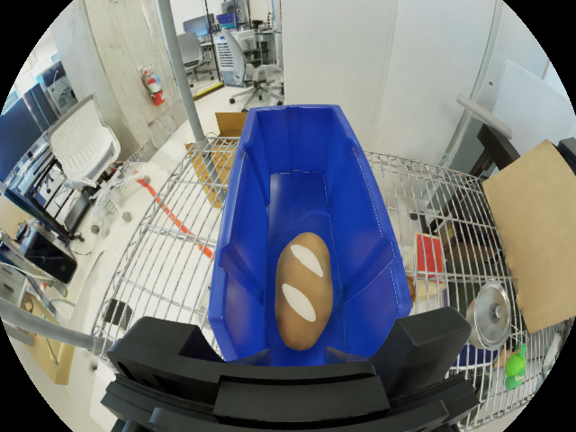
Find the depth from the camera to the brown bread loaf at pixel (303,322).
19.2 cm
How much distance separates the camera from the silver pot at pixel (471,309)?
20.1 cm
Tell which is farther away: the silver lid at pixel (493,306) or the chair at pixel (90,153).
the chair
